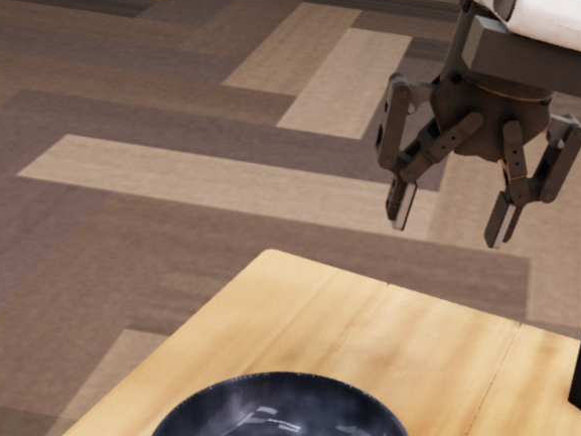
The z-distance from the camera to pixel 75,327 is 1.76 meters.
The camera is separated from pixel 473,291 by 1.89 meters.
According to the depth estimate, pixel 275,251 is 1.04 meters from the camera.
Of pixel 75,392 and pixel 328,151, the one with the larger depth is pixel 328,151.
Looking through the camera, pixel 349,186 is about 2.29 meters away.
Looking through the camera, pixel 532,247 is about 2.06 meters away.
